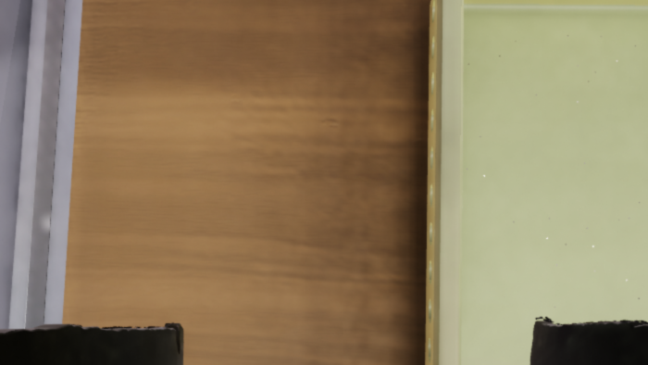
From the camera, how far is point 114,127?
0.738ft

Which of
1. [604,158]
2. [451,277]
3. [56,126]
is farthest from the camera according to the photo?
[56,126]

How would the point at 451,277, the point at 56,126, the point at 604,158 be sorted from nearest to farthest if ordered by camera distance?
the point at 451,277, the point at 604,158, the point at 56,126

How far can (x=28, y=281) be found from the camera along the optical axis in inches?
10.58

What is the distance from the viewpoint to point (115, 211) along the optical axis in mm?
222

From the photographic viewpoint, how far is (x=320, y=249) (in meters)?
0.215

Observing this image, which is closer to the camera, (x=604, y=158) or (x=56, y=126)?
(x=604, y=158)

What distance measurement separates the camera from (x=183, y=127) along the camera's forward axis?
0.223 meters

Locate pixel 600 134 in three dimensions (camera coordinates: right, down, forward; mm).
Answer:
(120, -21, 209)

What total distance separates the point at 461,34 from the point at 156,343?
109mm

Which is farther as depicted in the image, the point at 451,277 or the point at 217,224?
the point at 217,224

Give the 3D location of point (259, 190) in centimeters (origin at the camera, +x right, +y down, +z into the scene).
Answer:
(-2.9, 0.4, 21.9)

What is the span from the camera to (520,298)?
20.6cm

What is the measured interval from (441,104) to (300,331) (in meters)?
0.125

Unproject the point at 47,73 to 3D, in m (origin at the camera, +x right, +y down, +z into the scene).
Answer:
(-0.156, -0.061, 0.277)

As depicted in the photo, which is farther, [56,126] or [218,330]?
[56,126]

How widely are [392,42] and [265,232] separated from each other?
0.340 feet

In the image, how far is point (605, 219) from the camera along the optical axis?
0.206 m

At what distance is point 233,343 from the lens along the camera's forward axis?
214 mm

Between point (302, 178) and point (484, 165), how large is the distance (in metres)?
0.080

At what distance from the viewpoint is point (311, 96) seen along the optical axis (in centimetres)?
22.1

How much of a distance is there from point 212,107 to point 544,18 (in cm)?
15.4
